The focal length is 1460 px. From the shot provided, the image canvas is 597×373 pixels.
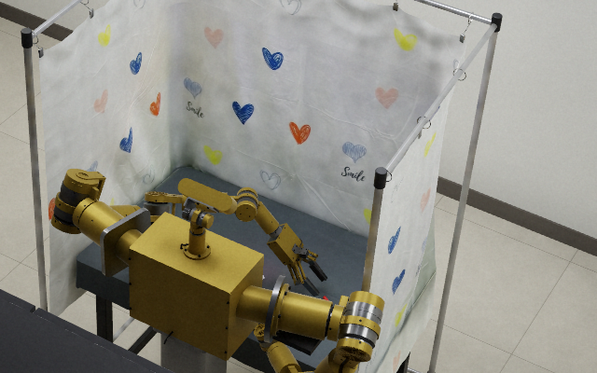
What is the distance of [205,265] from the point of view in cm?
373.3

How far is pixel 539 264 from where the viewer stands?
579.9cm

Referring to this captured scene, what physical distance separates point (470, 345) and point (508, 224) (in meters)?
0.731

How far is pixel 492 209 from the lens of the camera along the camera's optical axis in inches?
235.97

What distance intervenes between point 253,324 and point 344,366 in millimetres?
281

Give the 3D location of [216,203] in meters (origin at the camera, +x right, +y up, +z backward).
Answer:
(-0.205, -0.043, -3.669)

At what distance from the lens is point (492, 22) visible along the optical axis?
413.4 cm

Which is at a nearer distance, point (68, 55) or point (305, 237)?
point (68, 55)

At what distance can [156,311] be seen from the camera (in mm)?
3855

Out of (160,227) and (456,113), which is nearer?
(160,227)

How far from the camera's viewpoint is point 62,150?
426.8 centimetres

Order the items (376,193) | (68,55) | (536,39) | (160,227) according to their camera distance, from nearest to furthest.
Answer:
1. (376,193)
2. (160,227)
3. (68,55)
4. (536,39)

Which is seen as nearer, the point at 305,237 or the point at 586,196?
the point at 305,237

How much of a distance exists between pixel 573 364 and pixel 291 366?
1.712m

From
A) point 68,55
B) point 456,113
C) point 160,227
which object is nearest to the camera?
point 160,227

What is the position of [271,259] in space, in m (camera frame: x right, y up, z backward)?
(-0.084, -0.232, -4.630)

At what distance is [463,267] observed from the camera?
18.886ft

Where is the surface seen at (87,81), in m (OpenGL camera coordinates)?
(-0.615, 0.305, -4.248)

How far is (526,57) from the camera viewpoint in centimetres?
551.1

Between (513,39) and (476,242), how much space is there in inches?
34.30

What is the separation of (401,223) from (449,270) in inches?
33.02

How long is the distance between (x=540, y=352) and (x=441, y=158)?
0.975 metres

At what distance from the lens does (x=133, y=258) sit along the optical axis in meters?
3.778
